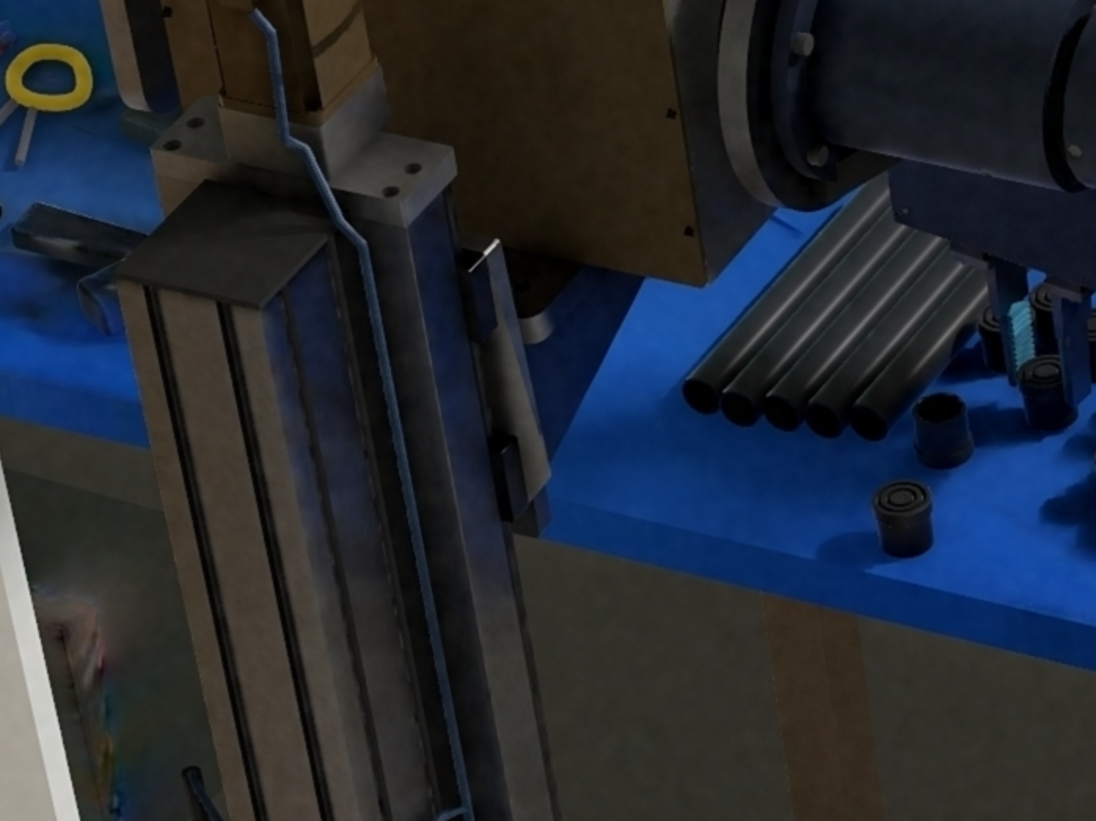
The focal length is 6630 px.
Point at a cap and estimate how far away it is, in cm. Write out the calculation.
Location: (1044, 404)
Edges: (1034, 357), (1058, 429)
Size in pixels = √((1058 - 1034)² + (429 - 357)²) = 76 px
Real size ≈ 4.2 cm
Depth = focal length × real size / size in pixels = 6630 × 4.2 / 76 = 366.4 cm
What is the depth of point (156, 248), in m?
3.053
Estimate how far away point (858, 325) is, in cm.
370.2
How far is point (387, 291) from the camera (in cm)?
308.3
